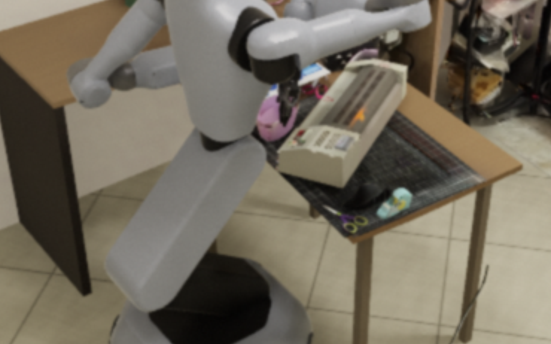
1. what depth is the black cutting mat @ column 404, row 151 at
Approximately 2.80m.
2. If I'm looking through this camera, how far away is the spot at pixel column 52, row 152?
Approximately 3.14m.
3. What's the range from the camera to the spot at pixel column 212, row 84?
Approximately 2.42m.
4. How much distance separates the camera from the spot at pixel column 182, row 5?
Approximately 2.37m.
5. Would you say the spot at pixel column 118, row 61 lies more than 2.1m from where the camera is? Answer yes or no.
Yes.
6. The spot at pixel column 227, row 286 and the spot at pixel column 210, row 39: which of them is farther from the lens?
The spot at pixel column 227, row 286.
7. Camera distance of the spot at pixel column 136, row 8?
Approximately 2.58m.
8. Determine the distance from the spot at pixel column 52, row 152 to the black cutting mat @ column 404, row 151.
Approximately 1.06m.
